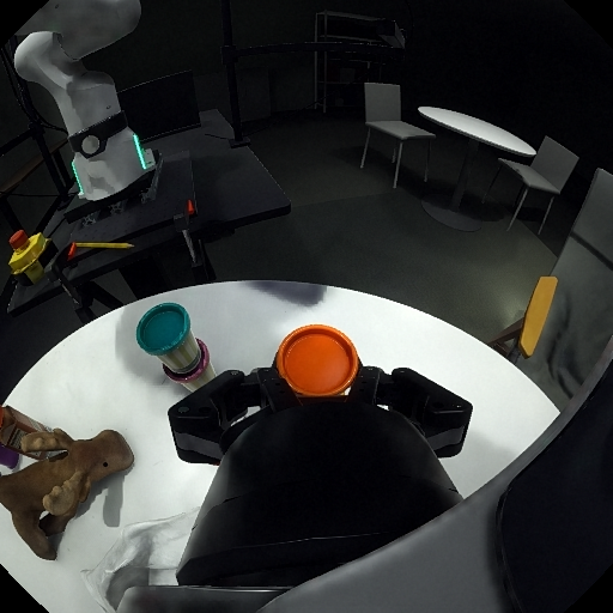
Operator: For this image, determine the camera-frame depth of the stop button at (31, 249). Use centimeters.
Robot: Roughly 31.5 centimeters from the viewpoint.
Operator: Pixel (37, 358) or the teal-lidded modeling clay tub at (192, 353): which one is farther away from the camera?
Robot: It's pixel (37, 358).
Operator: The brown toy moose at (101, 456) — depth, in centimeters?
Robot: 19.6 centimeters, roughly.
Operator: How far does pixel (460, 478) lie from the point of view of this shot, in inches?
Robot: Somewhere near 8.6 inches.
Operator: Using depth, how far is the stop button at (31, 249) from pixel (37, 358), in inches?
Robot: I'd say 53.7 inches.
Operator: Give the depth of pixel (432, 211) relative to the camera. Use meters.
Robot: It's about 1.798 meters away.
